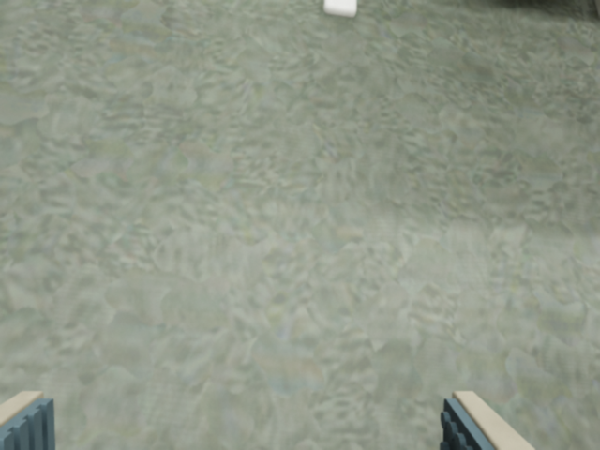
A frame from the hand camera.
Note to self: check how much farther the surface at x=158, y=22 is from the camera than the surface at x=207, y=306. Give it in centimetres.

Roughly 16.2 cm.

the depth at the surface at x=598, y=192, in centimetres?

That's 77.3 cm.

What's the camera's distance to the surface at x=305, y=202, in centimetres?

Its depth is about 68.0 cm.

